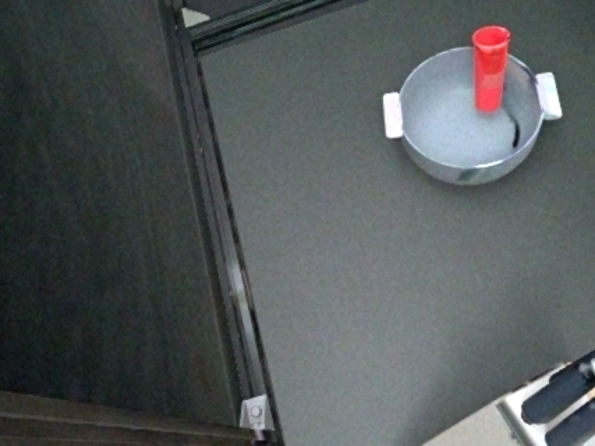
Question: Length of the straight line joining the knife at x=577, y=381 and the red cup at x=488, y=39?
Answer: 30.8 centimeters

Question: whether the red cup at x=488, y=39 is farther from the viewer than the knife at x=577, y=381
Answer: yes

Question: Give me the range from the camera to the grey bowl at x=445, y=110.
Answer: 52.6 centimeters

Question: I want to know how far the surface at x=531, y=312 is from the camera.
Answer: 44.5 centimeters

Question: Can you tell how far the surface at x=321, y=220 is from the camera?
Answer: 51.6 centimeters

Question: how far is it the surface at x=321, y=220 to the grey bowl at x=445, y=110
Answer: 15.5 centimeters

